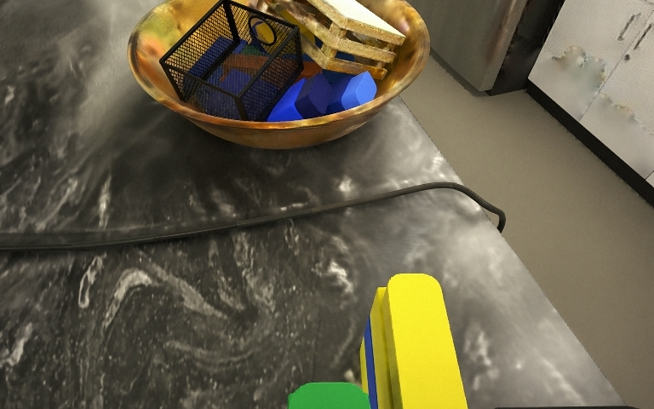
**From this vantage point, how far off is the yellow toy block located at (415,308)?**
roughly 18.6 centimeters

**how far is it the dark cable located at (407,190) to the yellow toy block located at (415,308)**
roughly 21.9 centimeters

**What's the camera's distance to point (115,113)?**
roughly 48.9 centimeters

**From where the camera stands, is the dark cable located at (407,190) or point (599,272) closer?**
the dark cable located at (407,190)

